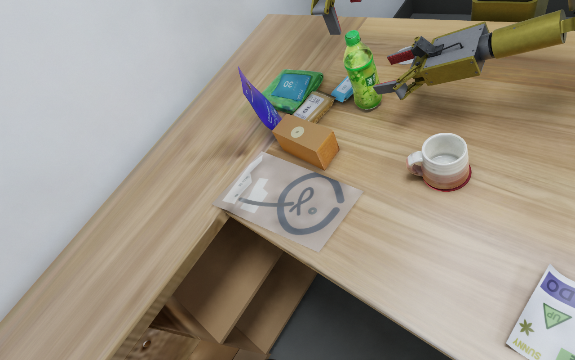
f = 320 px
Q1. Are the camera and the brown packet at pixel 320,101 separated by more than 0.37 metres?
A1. yes

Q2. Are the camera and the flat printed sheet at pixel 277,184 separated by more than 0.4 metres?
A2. yes

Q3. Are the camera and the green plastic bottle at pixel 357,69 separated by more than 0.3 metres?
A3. yes

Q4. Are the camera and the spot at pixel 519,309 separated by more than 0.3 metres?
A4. yes

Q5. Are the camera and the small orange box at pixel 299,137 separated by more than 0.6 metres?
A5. yes

